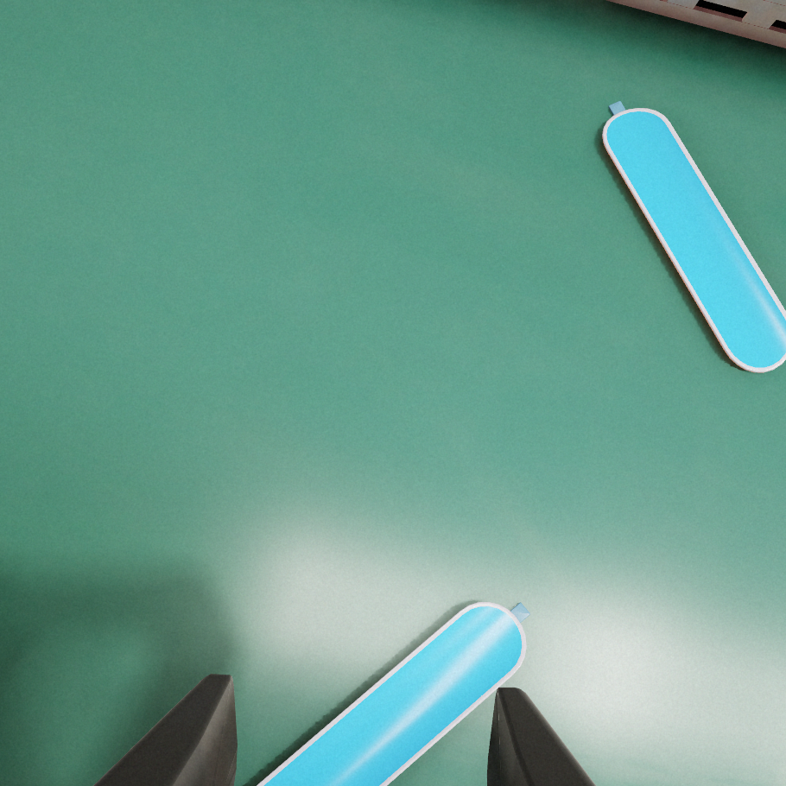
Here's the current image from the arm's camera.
is the gripper right of the blue strip near 719,299
True or false? False.
Are my fingertips within 7.4 centimeters of the spot at pixel 503,637? True or false? True.
Should you shift left or right to be lined up with the spot at pixel 128,70? Left.
What is the spot at pixel 361,754's position relative to the fingertips, in the tool frame? I need it in cm. Left by 0.2 centimeters, down by 4.2 centimeters and forward by 3.3 centimeters.
What up/down adjustment of the end effector, in its own frame, centers it on the blue strip near 719,299? I need it in cm. Up by 2.3 centimeters.
